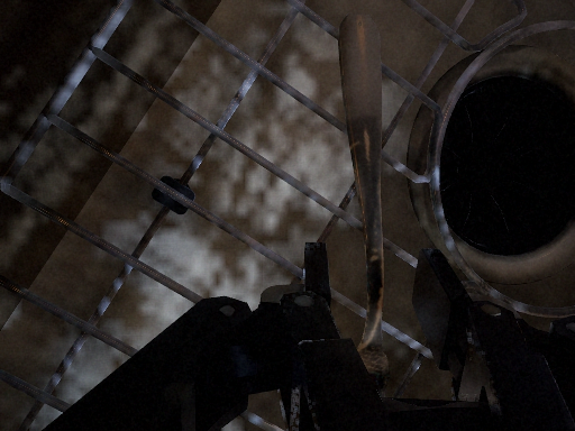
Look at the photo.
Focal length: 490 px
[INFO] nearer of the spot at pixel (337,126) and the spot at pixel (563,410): The spot at pixel (563,410).
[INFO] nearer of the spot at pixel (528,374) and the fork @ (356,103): The spot at pixel (528,374).
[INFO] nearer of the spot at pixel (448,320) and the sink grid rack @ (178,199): The spot at pixel (448,320).
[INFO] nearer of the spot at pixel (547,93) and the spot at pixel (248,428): The spot at pixel (248,428).
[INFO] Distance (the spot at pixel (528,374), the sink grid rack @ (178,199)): 120 millimetres.
